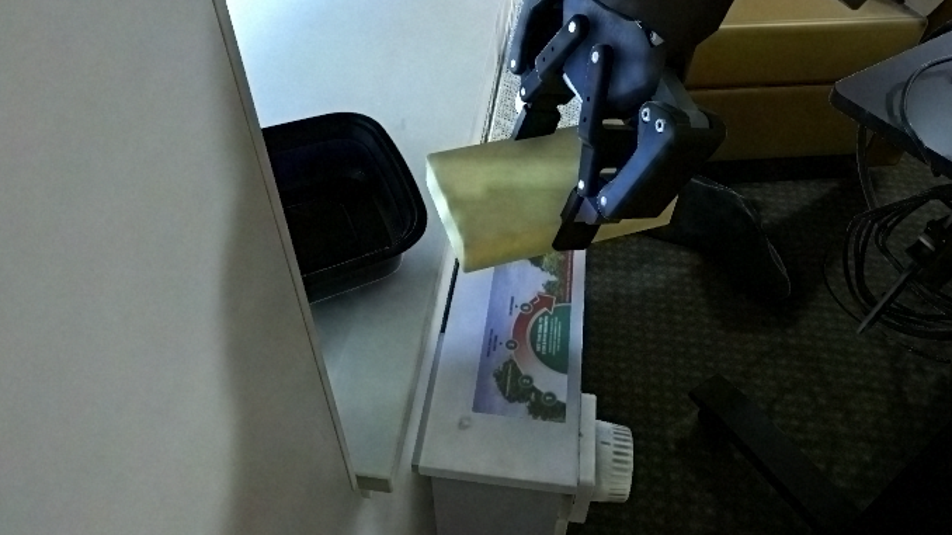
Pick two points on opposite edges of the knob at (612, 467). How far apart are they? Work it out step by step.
Real size ≈ 5.9 cm
Endpoints: (611, 500), (615, 424)
Size in the image = √((615 − 611)² + (500 − 424)²) = 76 px
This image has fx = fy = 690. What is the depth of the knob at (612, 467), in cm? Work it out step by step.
Distance from the camera = focal length × real size ÷ size in the image = 690 × 5.9 ÷ 76 = 53.6 cm
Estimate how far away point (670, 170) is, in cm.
27.7
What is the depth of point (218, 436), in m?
0.19
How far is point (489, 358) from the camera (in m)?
0.60
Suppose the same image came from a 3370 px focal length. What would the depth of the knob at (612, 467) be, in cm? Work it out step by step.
Distance from the camera = focal length × real size ÷ size in the image = 3370 × 5.9 ÷ 76 = 261.6 cm
